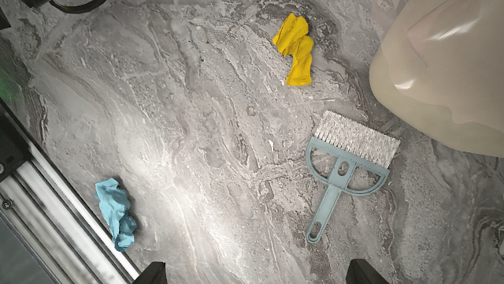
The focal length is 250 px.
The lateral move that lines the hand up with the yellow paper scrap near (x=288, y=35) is 43 mm right.
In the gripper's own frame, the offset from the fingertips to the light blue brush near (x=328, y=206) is 96 mm right, 124 mm down and 180 mm forward.
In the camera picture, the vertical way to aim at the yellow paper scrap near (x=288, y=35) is up.
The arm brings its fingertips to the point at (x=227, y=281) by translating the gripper 32 mm left, 220 mm down and 147 mm forward.
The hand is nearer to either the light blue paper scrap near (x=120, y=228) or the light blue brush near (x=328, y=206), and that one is the light blue brush.
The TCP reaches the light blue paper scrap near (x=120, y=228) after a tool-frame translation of 164 mm left, 146 mm down and 167 mm forward.
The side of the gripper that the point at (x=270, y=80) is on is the right.
